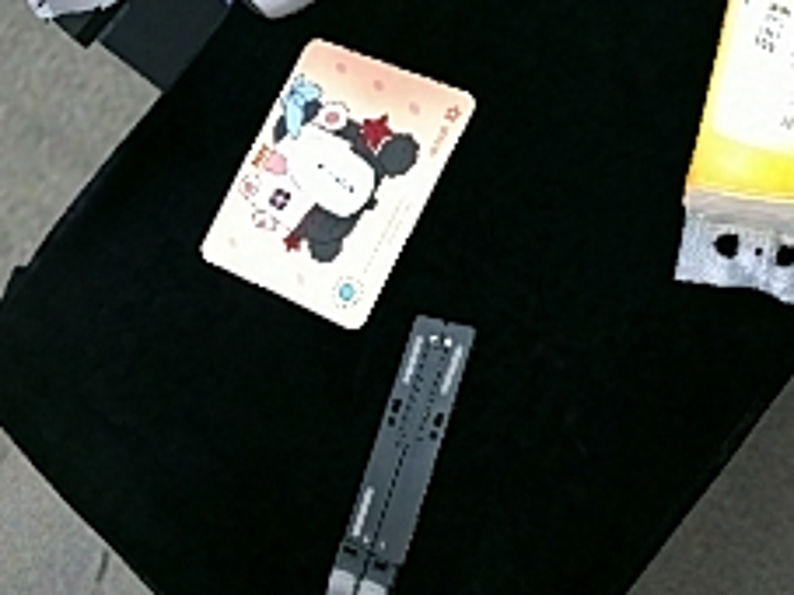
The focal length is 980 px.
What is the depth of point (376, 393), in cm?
92.3
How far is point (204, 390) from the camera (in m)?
0.98
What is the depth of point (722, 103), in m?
0.80
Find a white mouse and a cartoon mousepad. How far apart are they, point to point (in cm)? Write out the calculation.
White mouse: at (327, 162), depth ≈ 96.1 cm
Cartoon mousepad: at (355, 85), depth ≈ 100.5 cm
Offset in the image plane ≈ 8.9 cm
Depth offset = 100.5 - 96.1 = 4.4 cm
Distance = √(offset in the image plane² + depth offset²) = √(8.9² + 4.4²) = 9.9 cm
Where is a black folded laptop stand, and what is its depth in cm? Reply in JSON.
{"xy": [438, 365], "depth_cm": 89.6}
